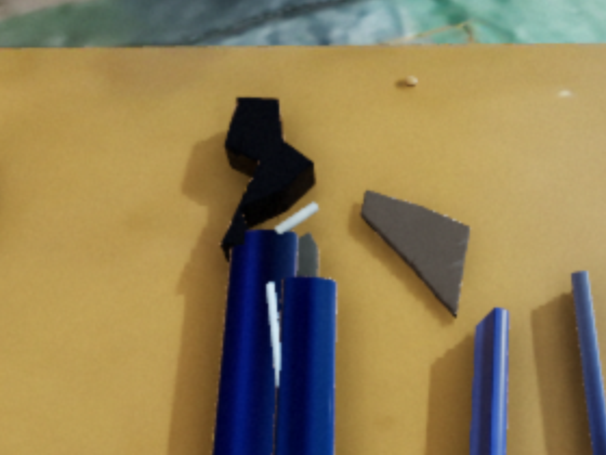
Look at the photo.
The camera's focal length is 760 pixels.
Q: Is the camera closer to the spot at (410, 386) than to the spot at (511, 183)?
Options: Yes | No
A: Yes
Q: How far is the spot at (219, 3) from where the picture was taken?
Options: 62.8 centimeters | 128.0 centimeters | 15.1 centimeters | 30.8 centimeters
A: 30.8 centimeters
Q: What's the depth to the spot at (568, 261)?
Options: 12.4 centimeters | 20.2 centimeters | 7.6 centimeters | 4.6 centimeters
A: 20.2 centimeters
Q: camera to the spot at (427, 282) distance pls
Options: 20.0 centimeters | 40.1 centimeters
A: 20.0 centimeters
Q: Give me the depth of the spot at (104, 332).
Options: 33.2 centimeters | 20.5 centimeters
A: 20.5 centimeters
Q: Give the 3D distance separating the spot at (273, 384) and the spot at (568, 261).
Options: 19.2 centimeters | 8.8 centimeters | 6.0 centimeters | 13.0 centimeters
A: 8.8 centimeters
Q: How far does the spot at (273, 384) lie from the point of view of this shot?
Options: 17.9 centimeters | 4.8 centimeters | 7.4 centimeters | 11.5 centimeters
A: 17.9 centimeters
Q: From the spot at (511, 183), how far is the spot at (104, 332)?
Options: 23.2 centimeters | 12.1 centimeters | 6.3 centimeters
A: 12.1 centimeters
